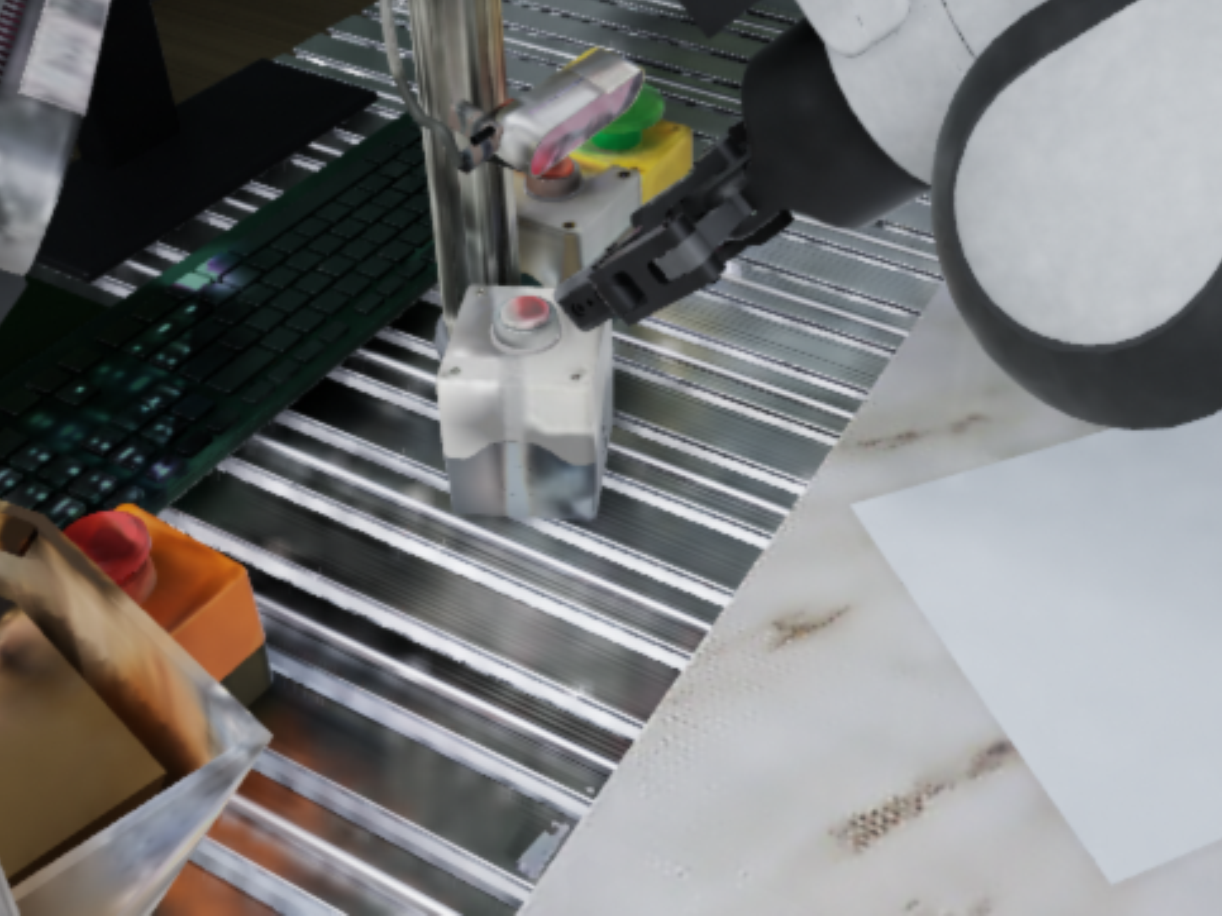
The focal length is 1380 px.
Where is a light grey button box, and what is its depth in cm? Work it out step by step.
Position in the image: (530, 378)
Endpoints: (517, 515), (530, 288)
Size in the image = √((530 - 517)² + (515 - 288)²) = 227 px
Real size ≈ 10.6 cm
Depth = focal length · real size / size in the image = 1380 · 10.6 / 227 = 64.4 cm
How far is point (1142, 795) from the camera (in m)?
0.534
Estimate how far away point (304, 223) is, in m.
0.804
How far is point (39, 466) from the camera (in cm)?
63.6
